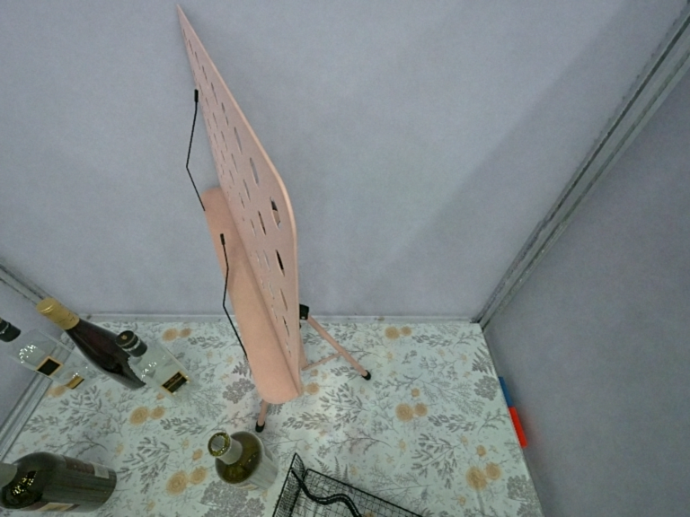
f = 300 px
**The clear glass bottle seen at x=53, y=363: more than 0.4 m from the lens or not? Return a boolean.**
true

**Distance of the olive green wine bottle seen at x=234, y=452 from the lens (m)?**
0.434 m

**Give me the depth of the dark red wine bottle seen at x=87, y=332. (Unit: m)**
0.575 m

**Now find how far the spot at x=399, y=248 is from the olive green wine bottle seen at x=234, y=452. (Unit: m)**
0.475 m

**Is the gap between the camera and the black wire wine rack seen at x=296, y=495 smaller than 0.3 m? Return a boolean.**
false

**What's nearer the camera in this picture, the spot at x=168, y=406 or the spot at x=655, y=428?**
the spot at x=655, y=428

